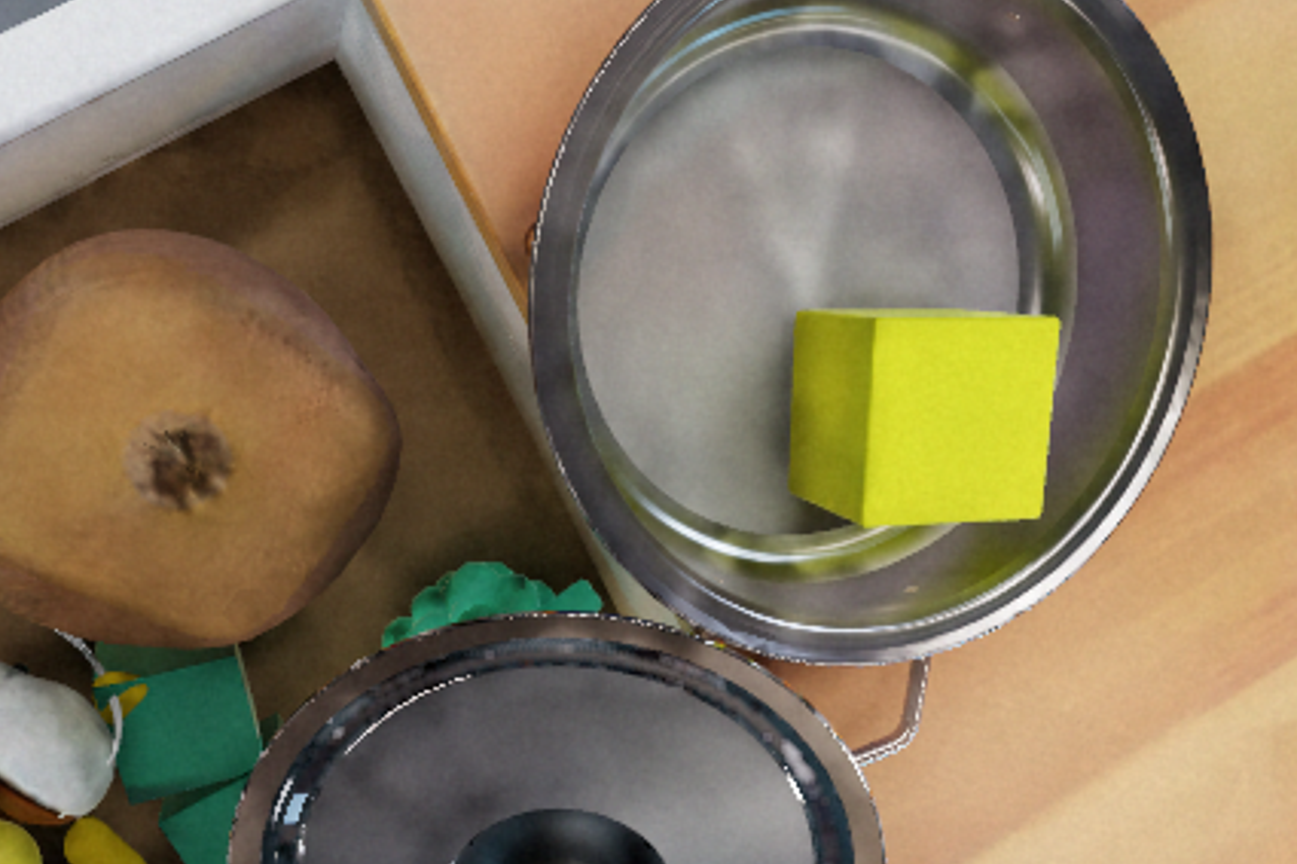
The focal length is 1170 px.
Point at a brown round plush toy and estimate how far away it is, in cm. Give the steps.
Location: (148, 419)
Endpoints: (3, 604), (311, 296)
Apparent size = sqrt((311 - 3)**2 + (604 - 296)**2) = 436 px
Actual size ~ 7.7 cm
Depth = focal length * actual size / apparent size = 1170 * 7.7 / 436 = 20.7 cm
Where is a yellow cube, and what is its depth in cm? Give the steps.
Location: (895, 416)
Endpoints: (790, 413), (1049, 423)
Apparent size = sqrt((1049 - 790)**2 + (423 - 413)**2) = 259 px
Actual size ~ 3.8 cm
Depth = focal length * actual size / apparent size = 1170 * 3.8 / 259 = 17.2 cm
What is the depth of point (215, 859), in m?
0.262
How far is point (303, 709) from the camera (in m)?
0.164
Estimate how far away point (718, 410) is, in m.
0.185
